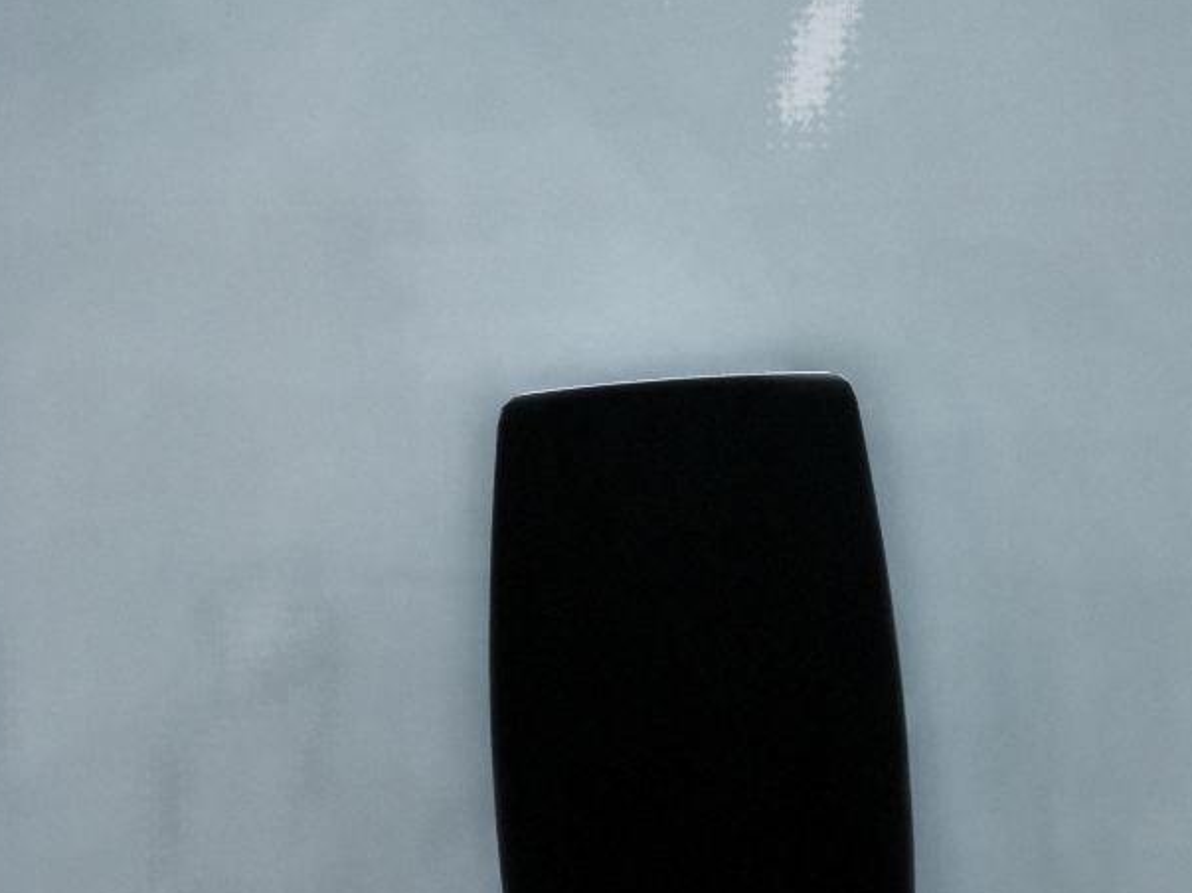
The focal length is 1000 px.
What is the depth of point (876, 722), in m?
0.123
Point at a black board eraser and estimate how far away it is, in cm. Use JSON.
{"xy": [681, 755], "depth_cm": 11.9}
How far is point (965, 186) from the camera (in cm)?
16.4
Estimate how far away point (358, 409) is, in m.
0.166
